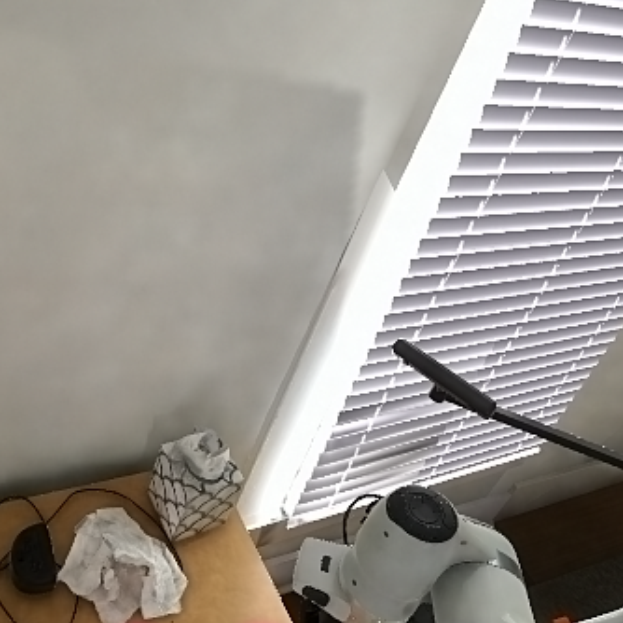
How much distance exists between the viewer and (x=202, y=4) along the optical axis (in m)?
0.77

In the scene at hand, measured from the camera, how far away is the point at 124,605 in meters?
1.15

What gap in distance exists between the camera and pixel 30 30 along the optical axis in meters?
0.68

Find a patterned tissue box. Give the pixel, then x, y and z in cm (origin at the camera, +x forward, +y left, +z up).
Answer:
(194, 502), at (121.4, 20.9, -30.9)

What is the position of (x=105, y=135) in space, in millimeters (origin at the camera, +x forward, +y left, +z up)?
(829, 269, 231)

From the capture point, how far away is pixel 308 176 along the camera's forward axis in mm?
1070

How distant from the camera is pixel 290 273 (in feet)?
3.98

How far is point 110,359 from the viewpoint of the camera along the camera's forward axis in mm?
1140

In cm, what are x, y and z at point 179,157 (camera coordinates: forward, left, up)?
(91.7, 18.6, 21.9)

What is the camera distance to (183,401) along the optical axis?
1.33 meters

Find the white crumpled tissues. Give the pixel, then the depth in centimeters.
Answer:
(124, 545), 114.9 centimeters

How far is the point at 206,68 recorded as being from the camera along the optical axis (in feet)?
2.74
